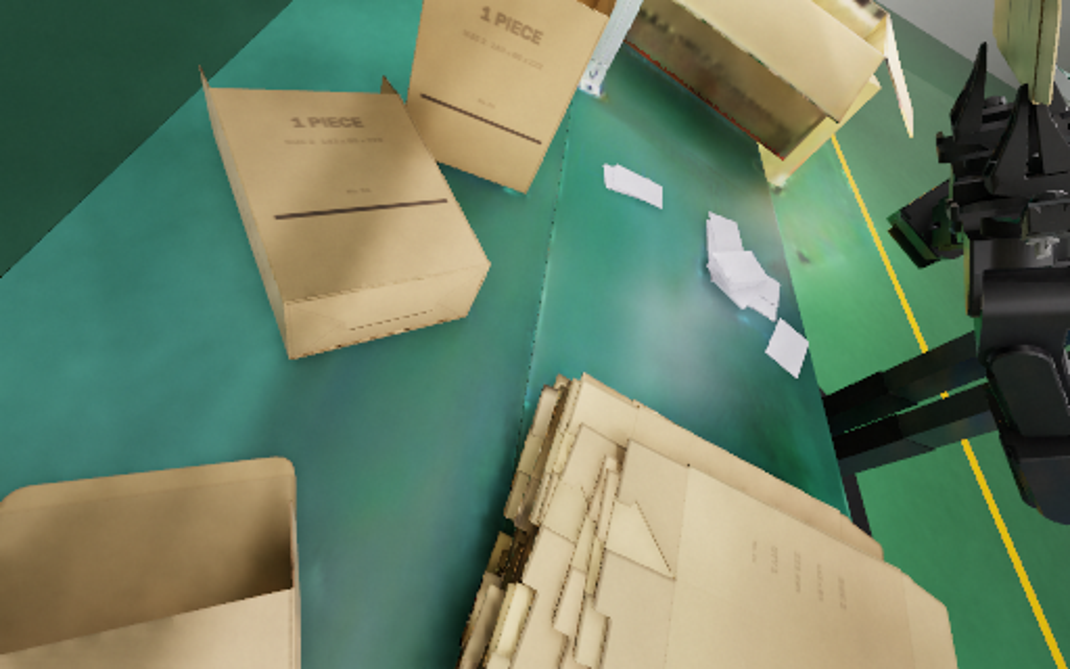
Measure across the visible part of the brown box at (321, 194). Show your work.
Physical span ≈ 17.2 cm
Endpoints: (242, 221), (432, 157)
Span in the image = sqrt((432 - 242)^2 + (221 - 157)^2) = 200 px
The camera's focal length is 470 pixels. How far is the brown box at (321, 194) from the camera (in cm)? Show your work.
Distance from the camera = focal length * physical span / span in the image = 470 * 17.2 / 200 = 40.4 cm
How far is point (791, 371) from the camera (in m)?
0.625
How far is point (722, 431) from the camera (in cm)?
52.9
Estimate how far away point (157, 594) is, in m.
0.288
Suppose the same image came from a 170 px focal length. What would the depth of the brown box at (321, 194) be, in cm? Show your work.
Distance from the camera = focal length * physical span / span in the image = 170 * 17.2 / 200 = 14.6 cm
